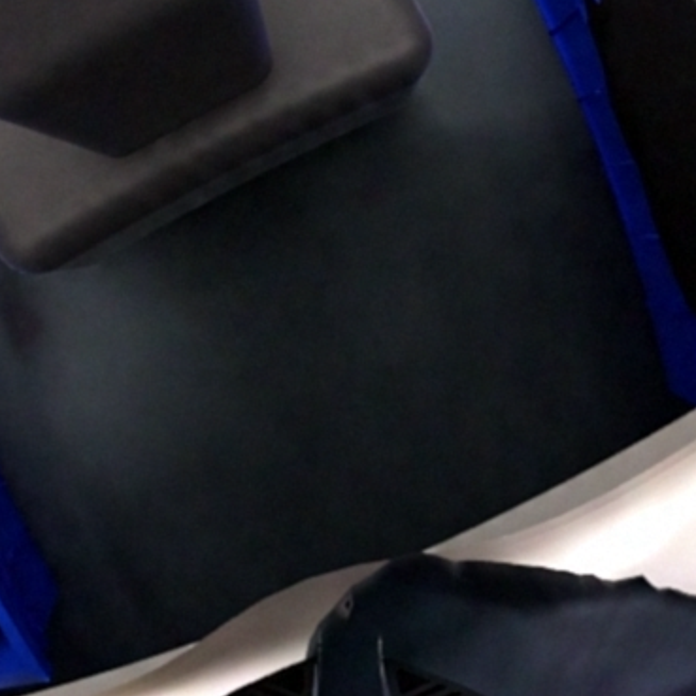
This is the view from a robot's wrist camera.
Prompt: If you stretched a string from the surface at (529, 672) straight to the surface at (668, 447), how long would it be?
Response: 0.058 metres

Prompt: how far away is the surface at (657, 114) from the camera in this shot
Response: 0.571 metres

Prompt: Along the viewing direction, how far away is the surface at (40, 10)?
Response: 0.212 metres

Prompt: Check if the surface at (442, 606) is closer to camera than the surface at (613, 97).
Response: yes

